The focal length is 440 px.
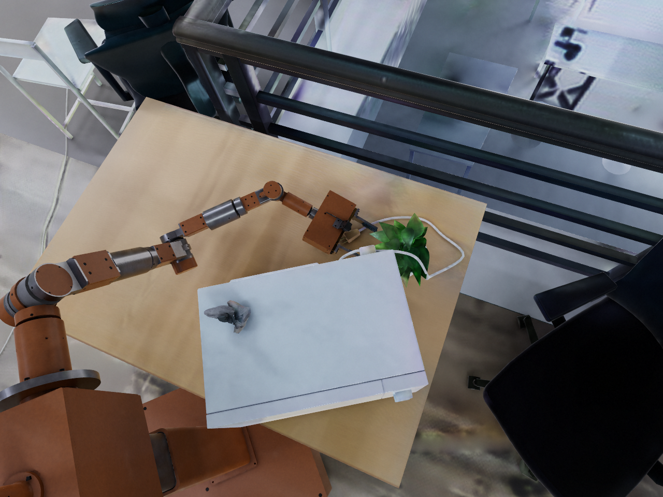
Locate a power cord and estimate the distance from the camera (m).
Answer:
(430, 276), 1.162 m

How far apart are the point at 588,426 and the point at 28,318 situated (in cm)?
150.0

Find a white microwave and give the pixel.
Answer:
[320,316]

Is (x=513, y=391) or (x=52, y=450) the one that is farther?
(x=513, y=391)

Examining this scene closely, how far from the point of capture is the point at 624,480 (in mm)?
1261

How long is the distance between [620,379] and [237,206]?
4.240 ft

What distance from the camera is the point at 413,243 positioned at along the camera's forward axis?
45.68 inches

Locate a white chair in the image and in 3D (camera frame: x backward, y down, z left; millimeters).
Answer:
(41, 59), at (-1851, -797, 1224)

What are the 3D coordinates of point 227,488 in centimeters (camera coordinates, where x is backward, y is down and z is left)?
(-155.1, 85.1, 36.7)

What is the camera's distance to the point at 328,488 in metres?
1.613

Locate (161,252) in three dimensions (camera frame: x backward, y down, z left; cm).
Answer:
(-110.5, 1.0, 42.8)

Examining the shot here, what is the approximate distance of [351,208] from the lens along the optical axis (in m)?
1.237

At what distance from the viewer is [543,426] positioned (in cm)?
136.2

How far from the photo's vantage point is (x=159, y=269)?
4.339 ft

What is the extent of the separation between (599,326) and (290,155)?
1.152 meters

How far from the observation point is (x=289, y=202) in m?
1.223

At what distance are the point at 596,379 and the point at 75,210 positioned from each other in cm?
175.3

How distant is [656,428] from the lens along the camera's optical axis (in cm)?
131.7

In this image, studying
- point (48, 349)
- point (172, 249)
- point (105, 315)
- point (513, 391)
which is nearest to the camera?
point (48, 349)
